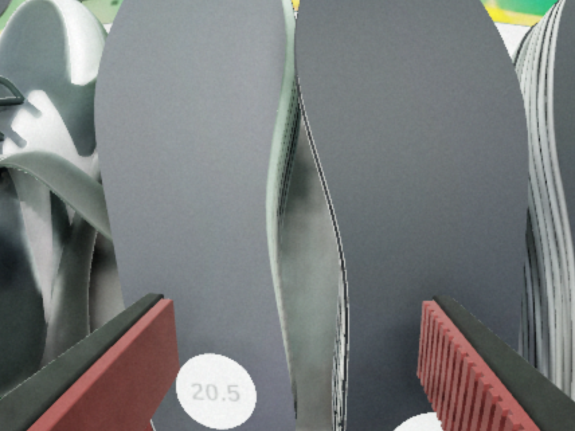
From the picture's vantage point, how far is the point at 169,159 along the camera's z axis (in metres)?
0.150

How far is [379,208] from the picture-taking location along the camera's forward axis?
0.422ft

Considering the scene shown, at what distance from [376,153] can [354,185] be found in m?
0.012

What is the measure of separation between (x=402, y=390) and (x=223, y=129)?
104 millimetres

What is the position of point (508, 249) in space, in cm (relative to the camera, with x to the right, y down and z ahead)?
(6.8, 1.1, 12.4)

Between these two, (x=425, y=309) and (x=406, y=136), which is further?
(x=406, y=136)

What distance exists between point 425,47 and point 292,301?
139 mm

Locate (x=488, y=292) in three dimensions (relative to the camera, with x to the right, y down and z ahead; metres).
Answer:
(0.061, 0.024, 0.123)

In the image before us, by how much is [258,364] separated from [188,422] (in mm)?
34

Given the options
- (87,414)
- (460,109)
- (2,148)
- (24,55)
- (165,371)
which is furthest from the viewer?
(24,55)

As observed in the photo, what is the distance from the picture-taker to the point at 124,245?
0.148m

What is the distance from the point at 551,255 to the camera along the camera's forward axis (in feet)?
0.512

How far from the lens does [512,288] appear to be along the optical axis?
122 mm

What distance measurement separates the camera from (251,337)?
0.462 ft

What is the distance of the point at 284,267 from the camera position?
0.729 feet

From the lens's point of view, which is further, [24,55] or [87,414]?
[24,55]

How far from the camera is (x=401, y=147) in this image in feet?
0.427

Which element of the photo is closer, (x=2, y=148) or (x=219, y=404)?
(x=219, y=404)

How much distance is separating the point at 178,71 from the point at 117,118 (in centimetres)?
2.9

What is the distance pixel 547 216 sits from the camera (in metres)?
0.156

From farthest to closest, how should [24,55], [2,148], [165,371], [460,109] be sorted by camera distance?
1. [24,55]
2. [2,148]
3. [460,109]
4. [165,371]

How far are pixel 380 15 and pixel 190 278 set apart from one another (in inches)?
4.35

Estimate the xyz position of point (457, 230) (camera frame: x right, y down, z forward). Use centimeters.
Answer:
(5.1, 0.5, 12.6)
